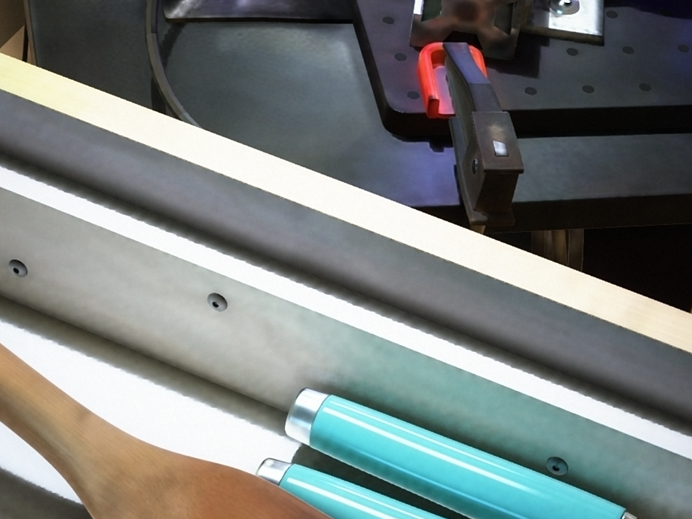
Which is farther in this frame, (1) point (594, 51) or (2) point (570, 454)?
(1) point (594, 51)

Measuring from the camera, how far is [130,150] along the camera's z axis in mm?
731

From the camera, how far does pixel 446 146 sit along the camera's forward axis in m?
0.861

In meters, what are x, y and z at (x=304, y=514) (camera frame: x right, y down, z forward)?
(-0.014, 0.085, 0.697)

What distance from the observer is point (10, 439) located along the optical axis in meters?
0.730

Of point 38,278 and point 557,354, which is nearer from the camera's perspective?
point 557,354

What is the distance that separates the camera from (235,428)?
0.746m

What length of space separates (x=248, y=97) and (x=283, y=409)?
16.8cm

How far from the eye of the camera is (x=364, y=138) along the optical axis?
0.858 m

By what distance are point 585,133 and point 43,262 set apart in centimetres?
24.7

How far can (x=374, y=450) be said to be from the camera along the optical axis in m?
0.713

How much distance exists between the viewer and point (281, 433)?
2.450 ft

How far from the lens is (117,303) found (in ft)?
2.486

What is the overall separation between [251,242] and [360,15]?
197mm

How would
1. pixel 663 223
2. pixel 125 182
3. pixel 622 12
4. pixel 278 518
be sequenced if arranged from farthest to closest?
pixel 622 12, pixel 663 223, pixel 125 182, pixel 278 518

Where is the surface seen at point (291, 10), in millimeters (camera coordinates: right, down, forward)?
(-24, -109, 912)

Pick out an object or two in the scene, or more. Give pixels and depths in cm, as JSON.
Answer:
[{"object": "thin curved cord", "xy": [167, 89], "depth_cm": 82.9}]

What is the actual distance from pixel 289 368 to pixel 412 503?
0.212ft
